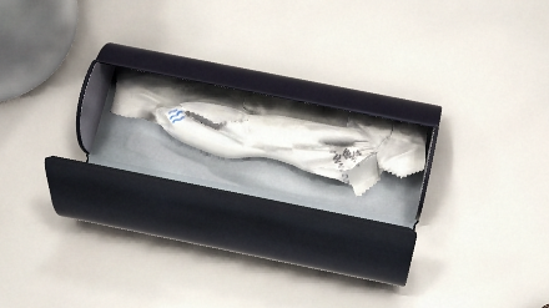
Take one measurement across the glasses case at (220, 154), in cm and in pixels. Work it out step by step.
Real size ≈ 17.0 cm
Endpoints: (76, 125), (425, 197)
Size in the image = sqrt((425 - 76)^2 + (197 - 125)^2) = 356 px
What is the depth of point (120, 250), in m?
0.51
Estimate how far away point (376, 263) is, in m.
0.46
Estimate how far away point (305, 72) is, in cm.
52.9
